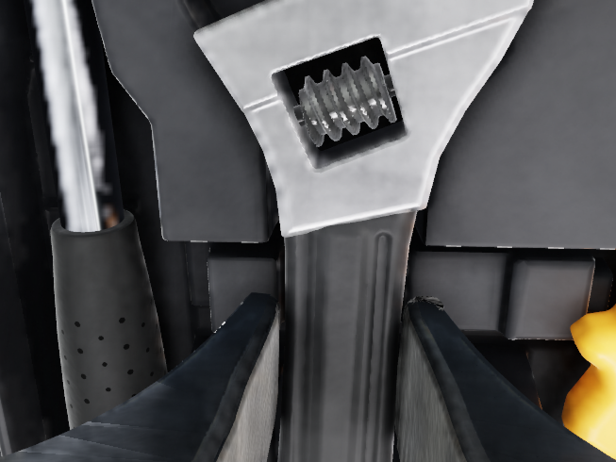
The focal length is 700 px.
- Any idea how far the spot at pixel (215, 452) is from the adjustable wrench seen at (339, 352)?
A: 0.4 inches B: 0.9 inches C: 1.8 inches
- C
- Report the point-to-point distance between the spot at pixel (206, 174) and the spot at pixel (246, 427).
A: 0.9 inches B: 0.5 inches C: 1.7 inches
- C
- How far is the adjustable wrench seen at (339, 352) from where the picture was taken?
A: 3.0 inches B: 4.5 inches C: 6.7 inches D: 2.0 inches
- B
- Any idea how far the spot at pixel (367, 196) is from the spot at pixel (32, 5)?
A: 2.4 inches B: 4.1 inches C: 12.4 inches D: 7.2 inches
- A
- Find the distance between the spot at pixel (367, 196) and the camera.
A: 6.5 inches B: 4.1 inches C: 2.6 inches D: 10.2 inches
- B
